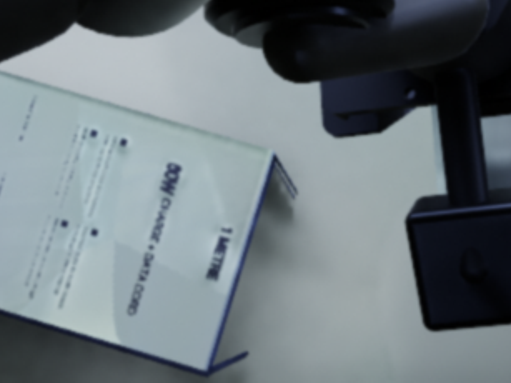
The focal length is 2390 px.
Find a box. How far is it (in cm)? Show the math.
Location: (168, 217)
Edge pixels: (53, 329), (120, 106)
Span in pixels = √((120 - 53)² + (329 - 106)²) = 233 px
True span ≈ 10.0 cm
Distance from the camera = focal length × true span / span in pixels = 2390 × 10.0 / 233 = 102.6 cm
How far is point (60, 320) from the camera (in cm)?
101.4
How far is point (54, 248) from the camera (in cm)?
102.1
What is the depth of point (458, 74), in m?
0.778
